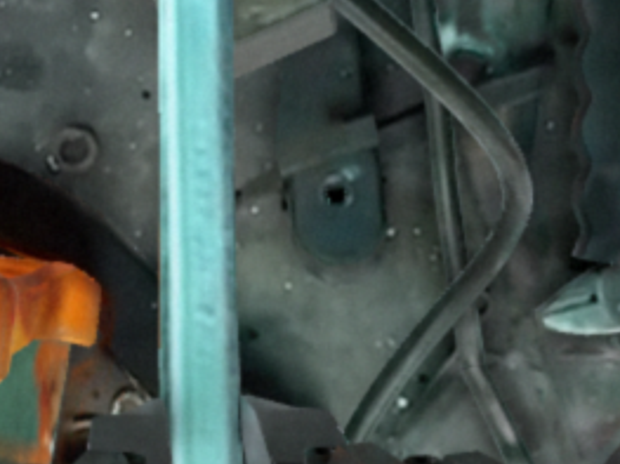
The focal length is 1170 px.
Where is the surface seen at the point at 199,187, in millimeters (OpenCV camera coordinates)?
(-22, -9, 228)

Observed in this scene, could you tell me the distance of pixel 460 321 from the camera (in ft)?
1.52

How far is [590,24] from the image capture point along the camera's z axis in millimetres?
448

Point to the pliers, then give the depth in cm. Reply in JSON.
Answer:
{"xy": [576, 305], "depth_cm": 45.5}

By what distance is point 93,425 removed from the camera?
0.19m

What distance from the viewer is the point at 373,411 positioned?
42.7 cm

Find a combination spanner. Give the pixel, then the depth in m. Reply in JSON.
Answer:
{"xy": [187, 22], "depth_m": 0.230}

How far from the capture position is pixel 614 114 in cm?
44.7

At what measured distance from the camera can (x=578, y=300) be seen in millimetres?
455

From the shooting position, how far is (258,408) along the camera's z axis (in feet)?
0.67

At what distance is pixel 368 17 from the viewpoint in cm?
34.2
